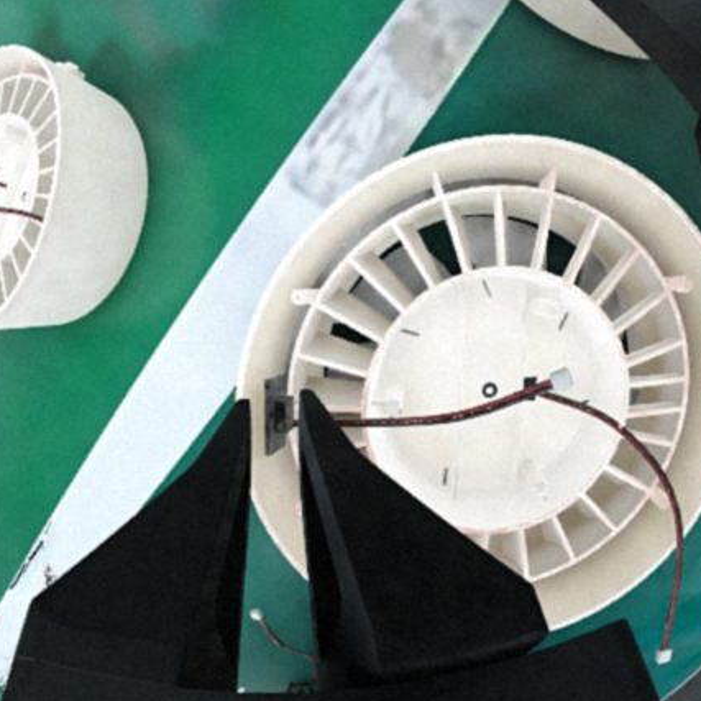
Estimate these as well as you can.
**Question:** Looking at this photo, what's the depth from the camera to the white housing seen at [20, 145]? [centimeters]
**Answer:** Roughly 17.8 centimeters.

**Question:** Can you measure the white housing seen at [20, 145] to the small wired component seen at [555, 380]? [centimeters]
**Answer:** Close to 25.7 centimeters.

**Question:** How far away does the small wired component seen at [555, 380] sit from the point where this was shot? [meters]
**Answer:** 0.088 meters or so.

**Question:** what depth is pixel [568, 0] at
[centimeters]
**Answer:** Depth: 12.5 centimeters.

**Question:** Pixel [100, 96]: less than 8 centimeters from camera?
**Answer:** nope

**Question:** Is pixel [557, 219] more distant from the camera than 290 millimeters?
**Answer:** nope

